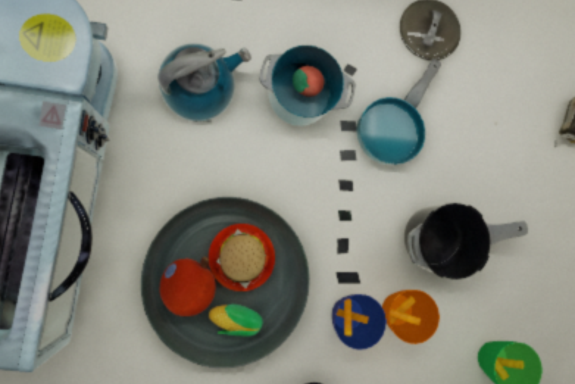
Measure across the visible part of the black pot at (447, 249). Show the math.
True span ≈ 11.5 cm
Endpoints: (451, 279), (473, 207)
Apparent span = sqrt((473 - 451)^2 + (279 - 207)^2) = 75 px
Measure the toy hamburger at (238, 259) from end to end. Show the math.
True span ≈ 7.7 cm
Endpoints: (223, 275), (260, 238)
Apparent span = sqrt((260 - 223)^2 + (275 - 238)^2) = 52 px
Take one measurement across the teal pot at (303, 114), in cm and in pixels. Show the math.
True span ≈ 12.2 cm
Endpoints: (269, 98), (339, 66)
Apparent span = sqrt((339 - 269)^2 + (98 - 66)^2) = 77 px
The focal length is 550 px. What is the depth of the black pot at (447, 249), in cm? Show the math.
Distance = focal length * true span / apparent span = 550 * 11.5 / 75 = 84.3 cm
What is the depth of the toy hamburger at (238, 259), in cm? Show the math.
Distance = focal length * true span / apparent span = 550 * 7.7 / 52 = 81.4 cm
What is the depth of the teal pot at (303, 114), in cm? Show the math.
Distance = focal length * true span / apparent span = 550 * 12.2 / 77 = 87.1 cm
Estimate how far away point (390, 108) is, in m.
0.932
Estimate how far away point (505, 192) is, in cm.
94.4
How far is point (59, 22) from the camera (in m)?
0.669
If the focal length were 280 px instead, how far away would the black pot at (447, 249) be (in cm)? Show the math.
Distance = focal length * true span / apparent span = 280 * 11.5 / 75 = 42.9 cm
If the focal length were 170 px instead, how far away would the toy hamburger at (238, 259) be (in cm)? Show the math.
Distance = focal length * true span / apparent span = 170 * 7.7 / 52 = 25.2 cm
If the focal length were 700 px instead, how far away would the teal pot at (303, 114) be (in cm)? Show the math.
Distance = focal length * true span / apparent span = 700 * 12.2 / 77 = 110.9 cm
